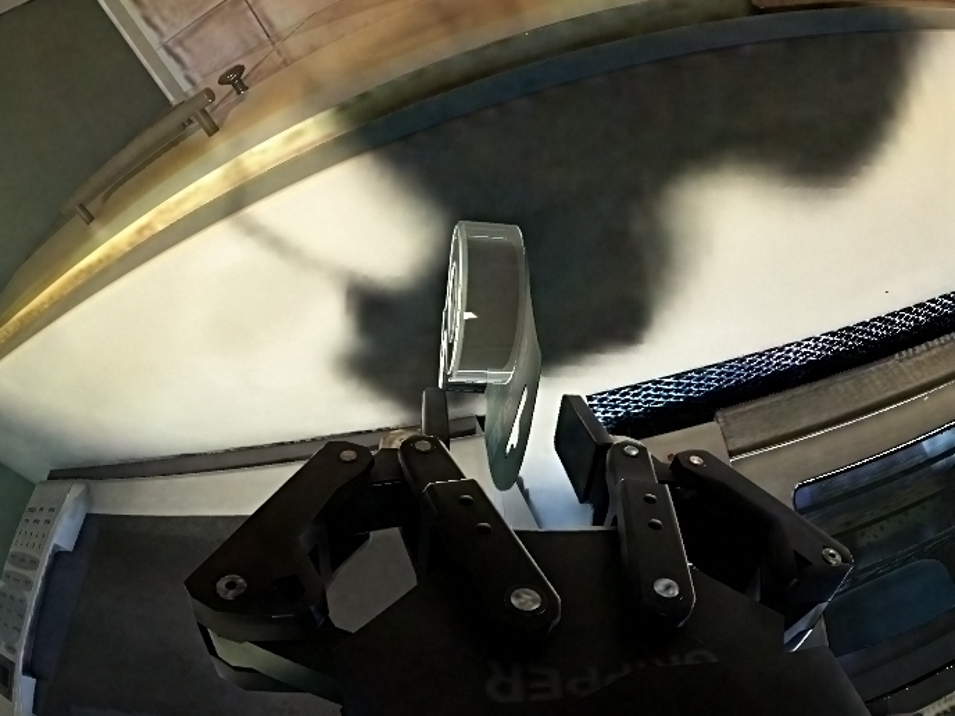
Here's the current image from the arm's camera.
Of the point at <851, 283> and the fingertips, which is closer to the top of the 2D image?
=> the point at <851, 283>
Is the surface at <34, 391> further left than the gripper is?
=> yes
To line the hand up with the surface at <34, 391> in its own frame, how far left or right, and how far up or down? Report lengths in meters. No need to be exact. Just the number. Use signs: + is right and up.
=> (-0.35, -0.06)
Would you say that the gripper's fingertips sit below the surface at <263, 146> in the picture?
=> yes
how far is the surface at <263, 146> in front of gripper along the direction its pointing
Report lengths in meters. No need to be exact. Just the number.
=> 0.08
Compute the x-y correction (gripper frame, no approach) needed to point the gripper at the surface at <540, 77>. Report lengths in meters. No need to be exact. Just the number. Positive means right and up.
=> (0.02, 0.12)
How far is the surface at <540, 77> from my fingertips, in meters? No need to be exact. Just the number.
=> 0.13
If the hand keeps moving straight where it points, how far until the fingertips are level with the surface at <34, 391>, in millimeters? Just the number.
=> 137
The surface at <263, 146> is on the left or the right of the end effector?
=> left
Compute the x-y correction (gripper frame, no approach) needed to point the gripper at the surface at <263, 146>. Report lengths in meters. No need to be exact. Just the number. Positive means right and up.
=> (-0.11, 0.10)
